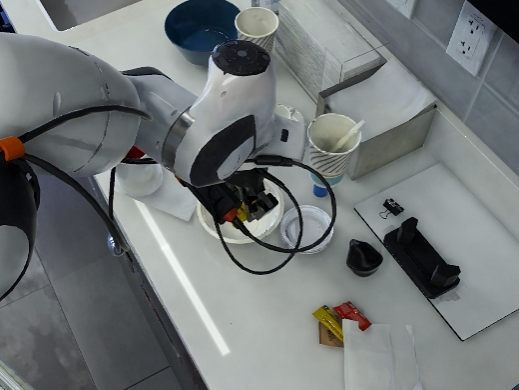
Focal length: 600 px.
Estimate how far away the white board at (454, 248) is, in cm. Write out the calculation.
True size ≈ 29.7 cm
Edge pixels: (401, 182), (508, 314)
Size in the image = sqrt((508 - 401)^2 + (314 - 182)^2) = 170 px
Distance from the camera = focal length * true size / size in the image = 600 * 29.7 / 170 = 104.8 cm
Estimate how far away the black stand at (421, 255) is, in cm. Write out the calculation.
True size ≈ 13.1 cm
Edge pixels: (399, 228), (450, 290)
Size in the image = sqrt((450 - 399)^2 + (290 - 228)^2) = 80 px
Distance from the camera = focal length * true size / size in the image = 600 * 13.1 / 80 = 98.2 cm
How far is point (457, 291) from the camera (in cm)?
100.1
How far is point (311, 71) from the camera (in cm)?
121.0
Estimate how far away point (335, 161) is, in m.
0.99
